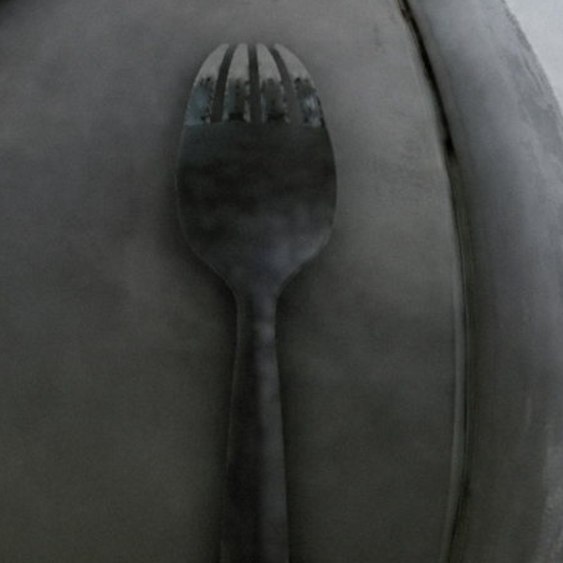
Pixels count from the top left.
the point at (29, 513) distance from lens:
6cm.
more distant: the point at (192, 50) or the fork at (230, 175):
The point at (192, 50).
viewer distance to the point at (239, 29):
10cm.
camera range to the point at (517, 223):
7cm.
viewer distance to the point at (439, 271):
8cm.
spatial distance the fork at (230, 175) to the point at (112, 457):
6cm.
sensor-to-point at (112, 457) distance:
6cm.
